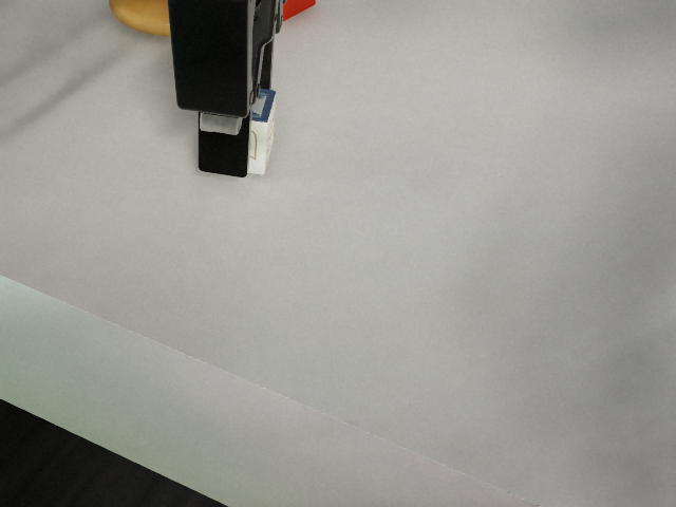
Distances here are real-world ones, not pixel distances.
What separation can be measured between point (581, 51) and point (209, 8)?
0.333 meters

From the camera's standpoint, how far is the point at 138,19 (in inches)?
18.41

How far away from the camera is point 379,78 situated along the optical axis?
468mm

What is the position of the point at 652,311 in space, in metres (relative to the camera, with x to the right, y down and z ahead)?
(0.133, 0.024, 0.341)

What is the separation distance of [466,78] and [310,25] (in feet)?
0.350

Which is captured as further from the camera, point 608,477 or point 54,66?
point 54,66

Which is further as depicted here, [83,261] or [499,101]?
[499,101]

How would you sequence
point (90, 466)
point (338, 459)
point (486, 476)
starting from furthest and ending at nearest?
point (90, 466) → point (338, 459) → point (486, 476)

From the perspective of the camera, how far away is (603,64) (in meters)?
0.517

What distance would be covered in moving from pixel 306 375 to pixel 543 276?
0.121 metres

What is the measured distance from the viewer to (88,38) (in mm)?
464

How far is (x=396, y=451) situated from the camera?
0.905ft

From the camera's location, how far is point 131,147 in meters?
0.387

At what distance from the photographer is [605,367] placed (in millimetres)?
313

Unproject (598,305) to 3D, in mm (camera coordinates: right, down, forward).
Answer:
(110, 22, 340)

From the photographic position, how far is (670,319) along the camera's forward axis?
33.9 cm

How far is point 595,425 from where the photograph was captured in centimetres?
29.0

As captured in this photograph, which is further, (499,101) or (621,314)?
(499,101)

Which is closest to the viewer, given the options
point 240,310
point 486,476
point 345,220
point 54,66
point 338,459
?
point 486,476

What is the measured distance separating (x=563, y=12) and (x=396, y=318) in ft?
1.153

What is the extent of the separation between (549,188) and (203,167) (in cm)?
17.2

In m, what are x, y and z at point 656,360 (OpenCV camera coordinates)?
(0.126, 0.043, 0.319)

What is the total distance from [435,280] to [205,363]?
0.346 ft
